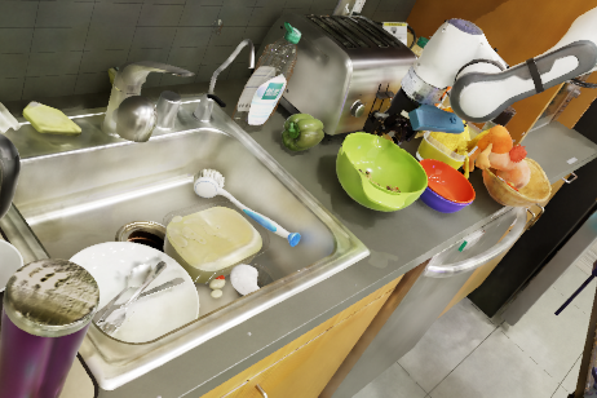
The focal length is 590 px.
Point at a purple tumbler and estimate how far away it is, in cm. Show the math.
Position in the image: (34, 341)
Endpoints: (1, 325), (86, 333)
Span in the image = √((86 - 1)² + (333 - 325)²) = 85 px
Physical span ≈ 7.4 cm
Depth = focal length × physical span / span in the image = 590 × 7.4 / 85 = 51.4 cm
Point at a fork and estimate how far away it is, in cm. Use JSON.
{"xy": [160, 268], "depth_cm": 97.3}
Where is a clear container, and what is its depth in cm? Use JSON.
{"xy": [206, 234], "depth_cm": 106.6}
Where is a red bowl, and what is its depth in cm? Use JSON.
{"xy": [437, 173], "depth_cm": 135.1}
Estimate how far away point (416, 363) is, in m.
2.099
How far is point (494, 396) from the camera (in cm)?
211.7
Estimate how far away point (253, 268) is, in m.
1.060
